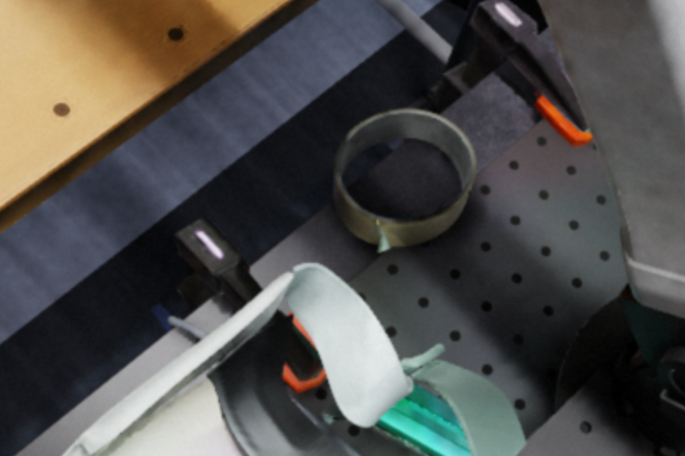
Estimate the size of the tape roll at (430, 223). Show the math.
True size ≈ 8.3 cm
Edges: (333, 192), (476, 161)
Size in the image = √((476 - 333)² + (192 - 161)²) = 146 px
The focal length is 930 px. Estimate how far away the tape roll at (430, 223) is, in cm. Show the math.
Depth = focal length × true size / size in the image = 930 × 8.3 / 146 = 52.9 cm
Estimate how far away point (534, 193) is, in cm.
55.7
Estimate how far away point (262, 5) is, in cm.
57.3
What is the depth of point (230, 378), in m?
0.324
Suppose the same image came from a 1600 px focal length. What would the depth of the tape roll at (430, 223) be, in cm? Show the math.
Depth = focal length × true size / size in the image = 1600 × 8.3 / 146 = 91.0 cm
